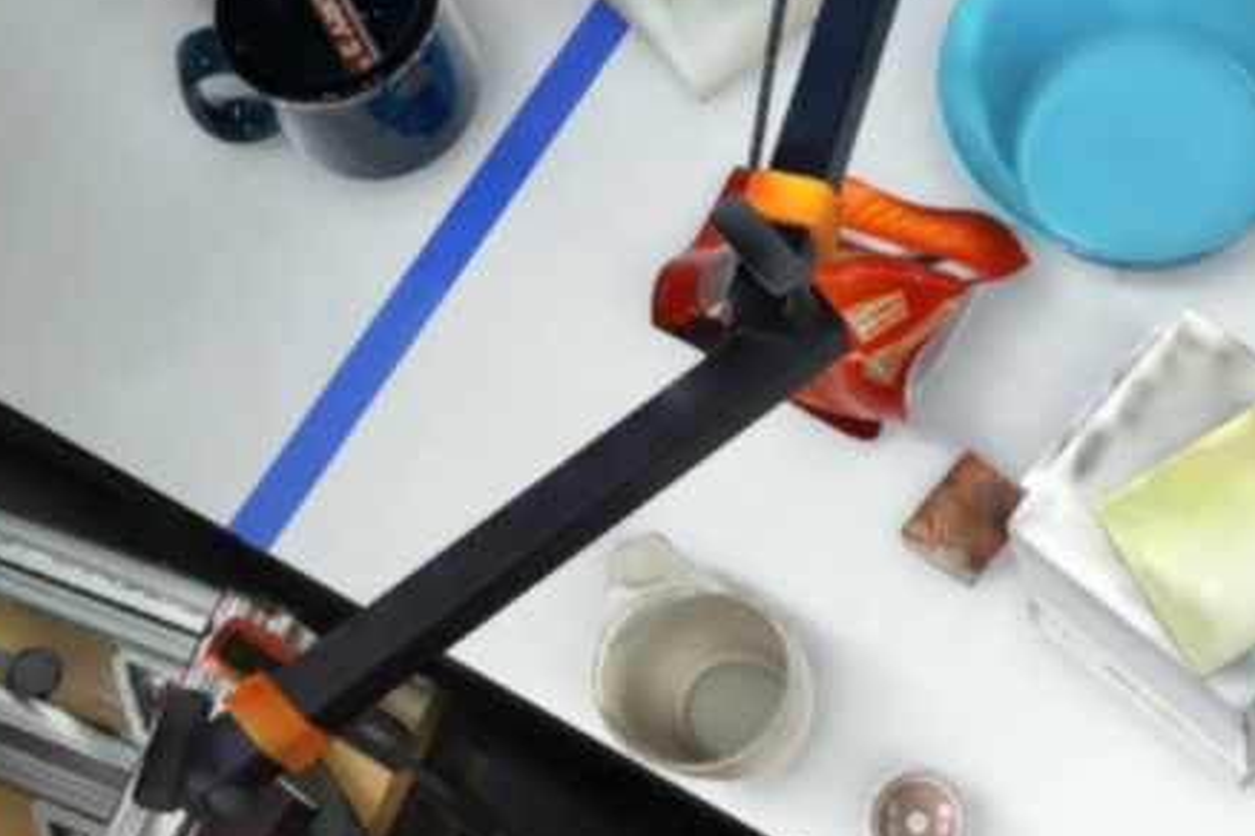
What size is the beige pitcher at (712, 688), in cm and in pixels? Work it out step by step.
Actual size ≈ 9.9 cm
Endpoints: (603, 616), (798, 746)
Size in the image = √((798 - 603)² + (746 - 616)²) = 234 px
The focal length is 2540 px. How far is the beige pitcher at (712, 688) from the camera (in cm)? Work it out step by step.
Distance = focal length · actual size / size in the image = 2540 · 9.9 / 234 = 107.5 cm
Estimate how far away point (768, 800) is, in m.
1.07
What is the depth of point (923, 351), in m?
1.07
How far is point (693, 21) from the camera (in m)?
1.15
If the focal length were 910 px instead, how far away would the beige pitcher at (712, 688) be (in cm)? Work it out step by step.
Distance = focal length · actual size / size in the image = 910 · 9.9 / 234 = 38.5 cm
